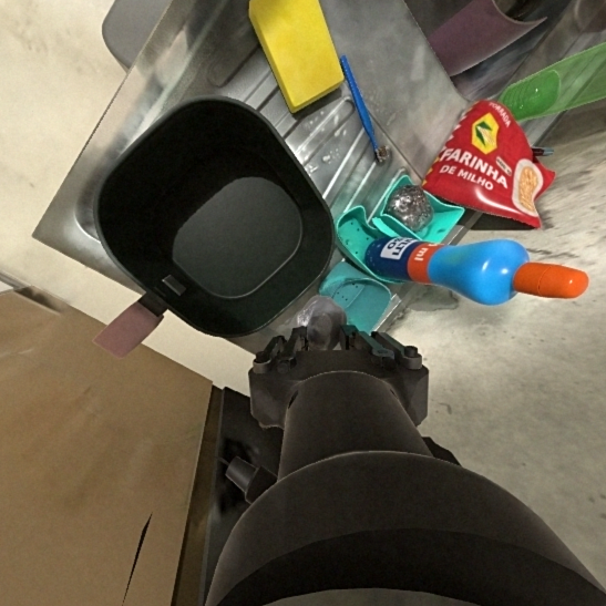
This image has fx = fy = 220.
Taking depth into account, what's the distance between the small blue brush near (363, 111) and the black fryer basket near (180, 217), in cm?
32.4 centimeters
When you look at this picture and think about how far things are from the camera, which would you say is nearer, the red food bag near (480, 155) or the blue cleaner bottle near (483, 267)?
The blue cleaner bottle
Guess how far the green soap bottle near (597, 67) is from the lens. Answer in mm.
277 millimeters
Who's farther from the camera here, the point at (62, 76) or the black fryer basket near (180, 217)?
The point at (62, 76)
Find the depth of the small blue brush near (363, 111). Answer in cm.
32.4 centimeters
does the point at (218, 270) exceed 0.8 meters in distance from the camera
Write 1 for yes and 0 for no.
0
